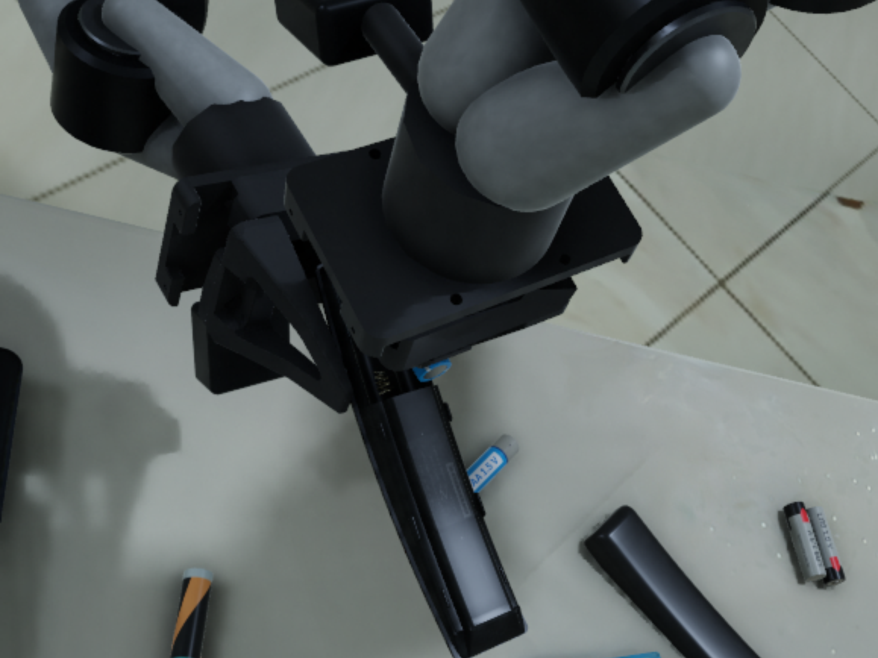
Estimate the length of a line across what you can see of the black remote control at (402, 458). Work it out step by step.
Actual span ≈ 3.4 cm
Endpoints: (373, 469), (455, 439)
Apparent span = sqrt((455 - 373)^2 + (469 - 439)^2) = 87 px
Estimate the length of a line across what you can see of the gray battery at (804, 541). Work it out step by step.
Actual span ≈ 5.0 cm
Endpoints: (792, 503), (816, 580)
Apparent span = sqrt((816 - 792)^2 + (580 - 503)^2) = 81 px
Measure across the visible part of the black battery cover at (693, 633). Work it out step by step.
Actual span ≈ 3.3 cm
Endpoints: (677, 648), (718, 612)
Apparent span = sqrt((718 - 677)^2 + (648 - 612)^2) = 55 px
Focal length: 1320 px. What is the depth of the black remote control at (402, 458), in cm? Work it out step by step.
Distance = focal length * actual span / apparent span = 1320 * 3.4 / 87 = 51.6 cm
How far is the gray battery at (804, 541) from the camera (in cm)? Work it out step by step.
Distance = focal length * actual span / apparent span = 1320 * 5.0 / 81 = 81.5 cm
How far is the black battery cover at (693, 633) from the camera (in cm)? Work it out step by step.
Distance = focal length * actual span / apparent span = 1320 * 3.3 / 55 = 79.2 cm
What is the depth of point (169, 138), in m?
0.59
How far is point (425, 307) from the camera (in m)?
0.40
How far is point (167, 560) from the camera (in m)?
0.65
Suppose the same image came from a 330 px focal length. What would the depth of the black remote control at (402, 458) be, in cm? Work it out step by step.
Distance = focal length * actual span / apparent span = 330 * 3.4 / 87 = 12.9 cm
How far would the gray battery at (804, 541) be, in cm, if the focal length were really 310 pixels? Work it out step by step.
Distance = focal length * actual span / apparent span = 310 * 5.0 / 81 = 19.1 cm
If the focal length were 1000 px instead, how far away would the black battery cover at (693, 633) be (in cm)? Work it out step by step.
Distance = focal length * actual span / apparent span = 1000 * 3.3 / 55 = 60.0 cm
